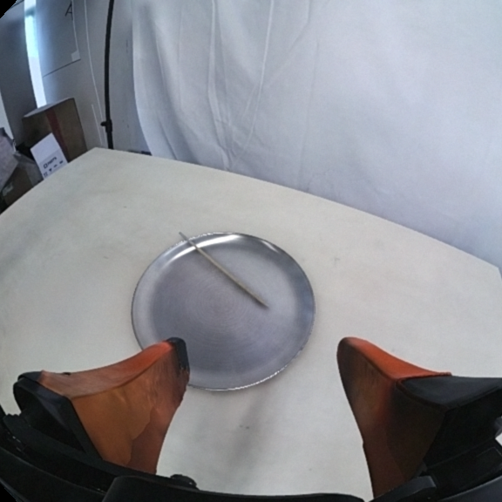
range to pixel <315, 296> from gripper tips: 27.0 cm.
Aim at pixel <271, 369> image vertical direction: Down.
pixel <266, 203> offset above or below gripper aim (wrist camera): Up 9.0 cm.
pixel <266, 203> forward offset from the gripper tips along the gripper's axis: 43.0 cm.
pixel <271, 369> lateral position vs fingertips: Right 0.3 cm.
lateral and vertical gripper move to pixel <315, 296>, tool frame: Right 7.0 cm, down 5.7 cm.
